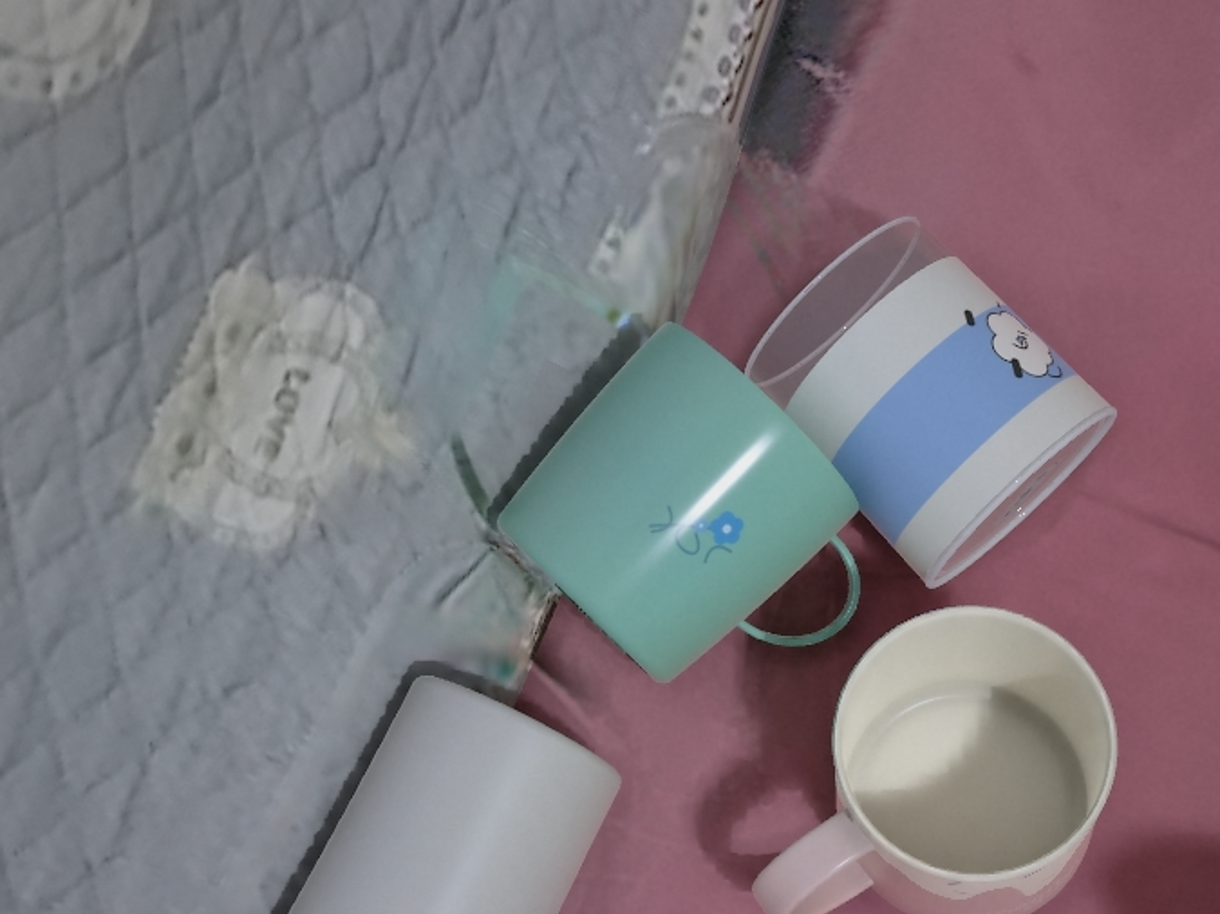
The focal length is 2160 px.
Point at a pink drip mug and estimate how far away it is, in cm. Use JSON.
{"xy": [1000, 820], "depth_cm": 70.5}
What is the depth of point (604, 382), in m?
0.741
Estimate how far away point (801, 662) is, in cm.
73.2
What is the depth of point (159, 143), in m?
0.614
